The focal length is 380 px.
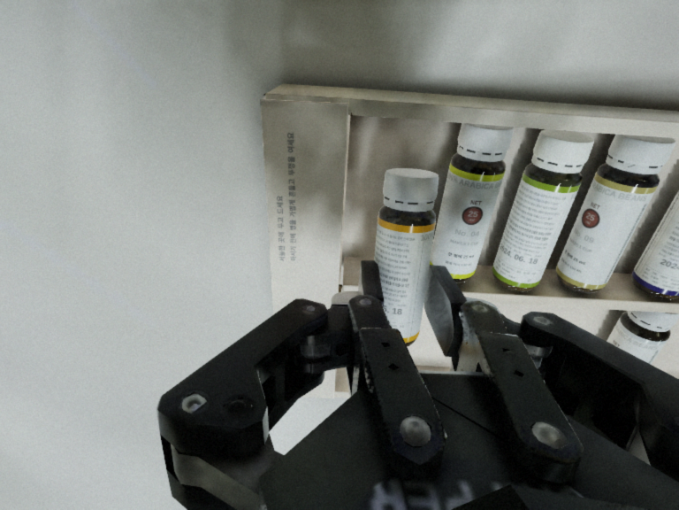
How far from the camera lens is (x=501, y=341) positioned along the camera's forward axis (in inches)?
4.04

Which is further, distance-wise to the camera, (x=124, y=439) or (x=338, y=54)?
(x=124, y=439)

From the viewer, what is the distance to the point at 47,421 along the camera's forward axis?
31.8 cm

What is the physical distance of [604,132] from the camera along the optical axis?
0.498 ft

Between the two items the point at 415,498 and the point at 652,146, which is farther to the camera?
the point at 652,146

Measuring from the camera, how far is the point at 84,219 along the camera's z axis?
21.2 centimetres

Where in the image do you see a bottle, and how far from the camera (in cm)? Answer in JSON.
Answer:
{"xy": [616, 213], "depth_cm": 17.1}

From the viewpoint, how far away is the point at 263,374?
9.8cm

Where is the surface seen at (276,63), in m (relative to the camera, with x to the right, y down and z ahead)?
(-0.028, -0.084, 0.167)

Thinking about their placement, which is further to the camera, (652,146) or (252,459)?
(652,146)

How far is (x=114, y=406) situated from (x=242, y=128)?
0.842ft

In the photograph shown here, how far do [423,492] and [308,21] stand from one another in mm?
168

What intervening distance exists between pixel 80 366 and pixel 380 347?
277 millimetres

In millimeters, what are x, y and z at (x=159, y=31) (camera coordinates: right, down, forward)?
(-77, -95, 162)

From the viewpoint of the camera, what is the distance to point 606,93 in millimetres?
169

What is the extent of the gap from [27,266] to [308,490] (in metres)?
0.248

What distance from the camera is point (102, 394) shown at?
0.296 metres

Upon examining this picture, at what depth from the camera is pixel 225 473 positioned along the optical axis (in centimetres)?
7.7
